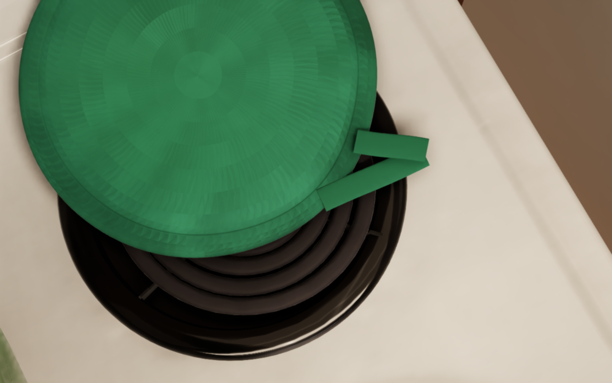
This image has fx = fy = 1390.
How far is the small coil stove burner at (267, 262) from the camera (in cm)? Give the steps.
Physical size: about 11.5 cm
Edges: (149, 286), (362, 243)
Apparent size = sqrt((362 - 149)^2 + (286 - 243)^2) = 217 px
Depth = focal length * physical size / apparent size = 1390 * 11.5 / 217 = 73.7 cm
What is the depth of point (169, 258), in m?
0.732
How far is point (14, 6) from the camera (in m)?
0.766
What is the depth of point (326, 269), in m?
0.733
